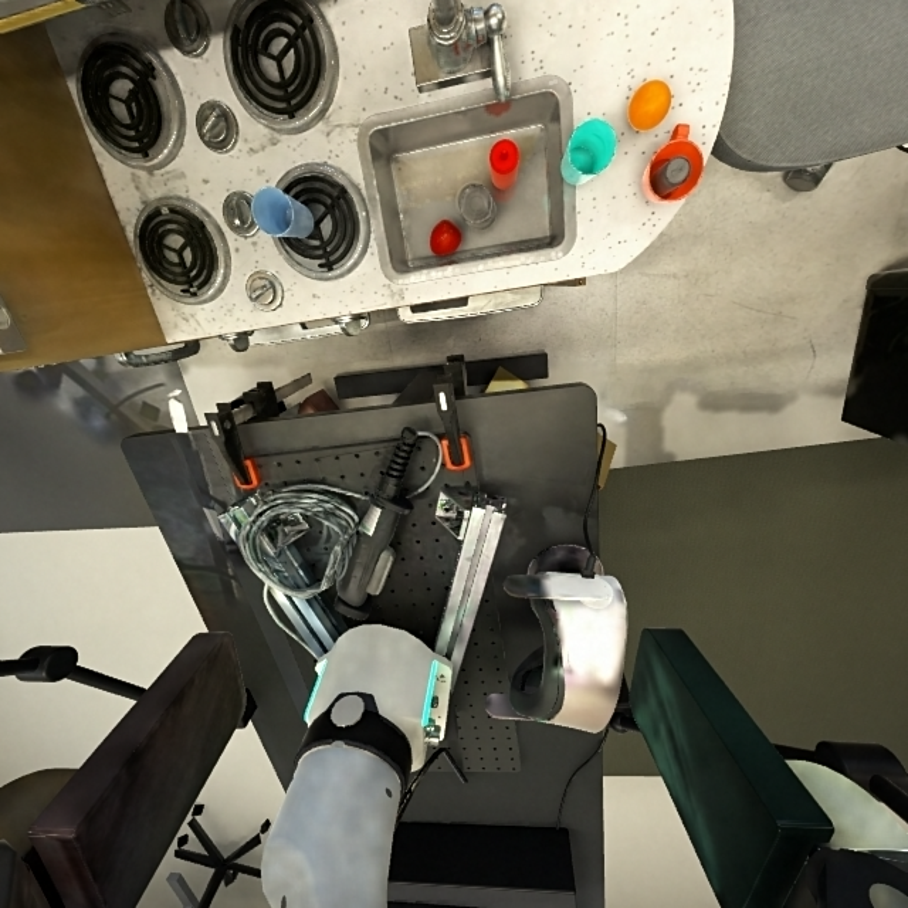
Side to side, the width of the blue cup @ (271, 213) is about 4.9 cm.
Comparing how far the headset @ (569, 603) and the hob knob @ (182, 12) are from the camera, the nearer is the headset.
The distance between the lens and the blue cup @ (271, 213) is 48.8 cm.
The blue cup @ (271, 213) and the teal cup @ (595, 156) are 38.4 cm apart.
